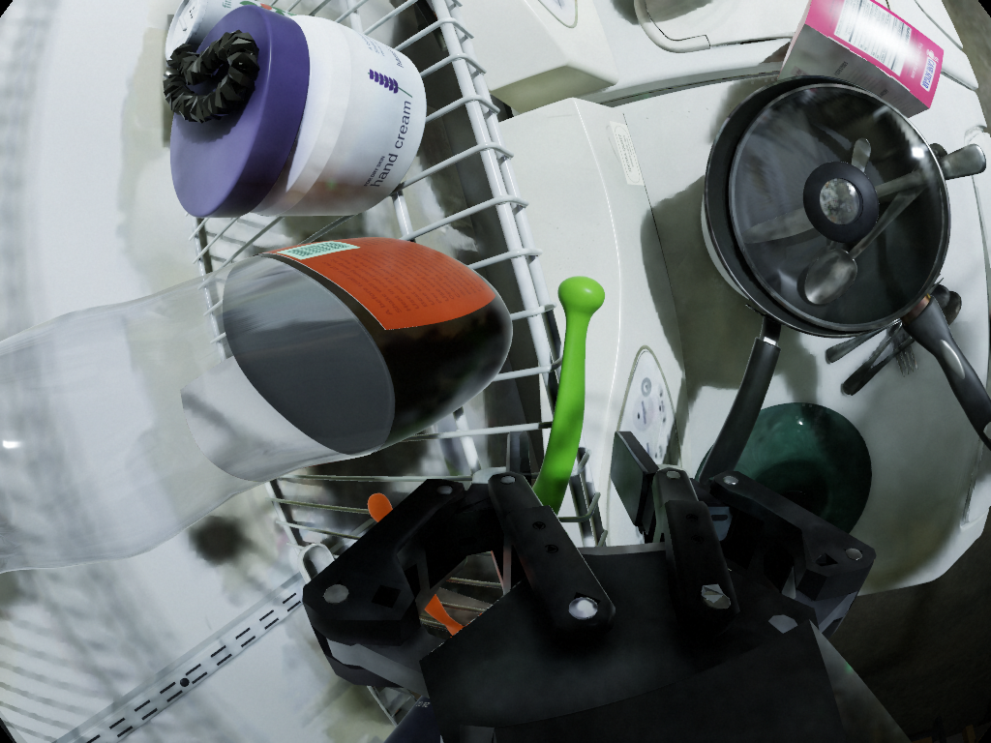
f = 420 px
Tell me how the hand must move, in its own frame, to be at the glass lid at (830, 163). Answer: Expressed in the hand's own frame, the displacement to the glass lid at (830, 163) is 0.18 m to the right, 0.15 m up and 0.06 m forward.
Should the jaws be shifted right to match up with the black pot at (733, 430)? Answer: yes
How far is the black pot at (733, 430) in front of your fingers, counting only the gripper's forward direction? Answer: Along the gripper's pointing direction, the black pot at (733, 430) lies ahead of the fingertips by 0.13 m.
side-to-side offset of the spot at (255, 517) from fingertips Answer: The off-center distance of the spot at (255, 517) from the gripper centerline is 0.26 m to the left.
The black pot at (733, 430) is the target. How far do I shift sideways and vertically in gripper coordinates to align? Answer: Aligning the claw with the black pot at (733, 430) in the gripper's own frame takes 0.17 m to the right and 0.05 m down.
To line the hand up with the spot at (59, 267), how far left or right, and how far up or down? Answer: Relative to where the gripper currently aims, the spot at (59, 267) lies 0.38 m to the left and 0.10 m up.
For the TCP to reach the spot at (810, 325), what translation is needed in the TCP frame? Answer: In the tool frame, the spot at (810, 325) is offset from the fingertips by 0.22 m to the right, 0.04 m up and 0.11 m forward.
